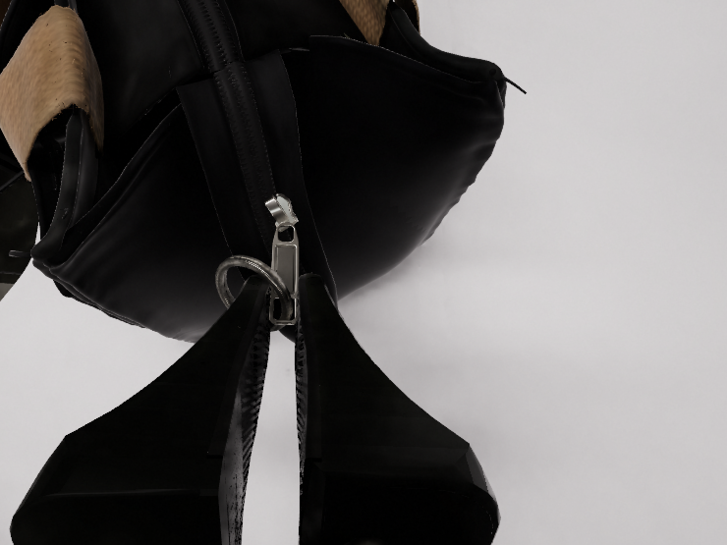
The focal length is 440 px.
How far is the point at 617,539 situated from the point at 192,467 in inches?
12.37

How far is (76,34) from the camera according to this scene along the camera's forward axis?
0.09m

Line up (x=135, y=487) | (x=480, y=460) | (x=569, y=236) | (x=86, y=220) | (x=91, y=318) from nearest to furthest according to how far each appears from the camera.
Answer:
(x=135, y=487) < (x=86, y=220) < (x=91, y=318) < (x=480, y=460) < (x=569, y=236)

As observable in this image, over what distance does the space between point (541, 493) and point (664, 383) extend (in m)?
0.10

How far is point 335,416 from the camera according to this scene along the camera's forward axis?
63 millimetres

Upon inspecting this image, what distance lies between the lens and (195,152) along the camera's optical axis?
113 mm

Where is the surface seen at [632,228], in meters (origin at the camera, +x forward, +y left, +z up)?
(0.310, -0.174, 0.031)

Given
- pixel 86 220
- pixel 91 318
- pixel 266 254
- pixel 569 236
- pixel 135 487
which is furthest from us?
pixel 569 236

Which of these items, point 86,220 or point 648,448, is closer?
point 86,220

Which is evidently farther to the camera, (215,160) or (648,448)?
(648,448)

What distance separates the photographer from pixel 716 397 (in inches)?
12.00

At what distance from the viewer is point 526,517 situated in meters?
0.28

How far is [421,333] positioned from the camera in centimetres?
28.3

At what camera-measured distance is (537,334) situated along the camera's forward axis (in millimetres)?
293

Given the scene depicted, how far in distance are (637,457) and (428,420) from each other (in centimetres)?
28.8

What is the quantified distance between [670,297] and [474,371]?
13.7 centimetres

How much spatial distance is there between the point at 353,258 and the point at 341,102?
93 mm

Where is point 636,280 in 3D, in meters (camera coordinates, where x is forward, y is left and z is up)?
(0.306, -0.172, -0.003)

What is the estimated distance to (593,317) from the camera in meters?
0.30

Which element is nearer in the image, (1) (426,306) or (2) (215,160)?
(2) (215,160)

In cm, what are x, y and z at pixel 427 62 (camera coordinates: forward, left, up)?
(10.4, -1.5, 5.1)

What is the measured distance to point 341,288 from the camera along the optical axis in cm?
23.6

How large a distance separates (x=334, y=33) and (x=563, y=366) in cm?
25.1
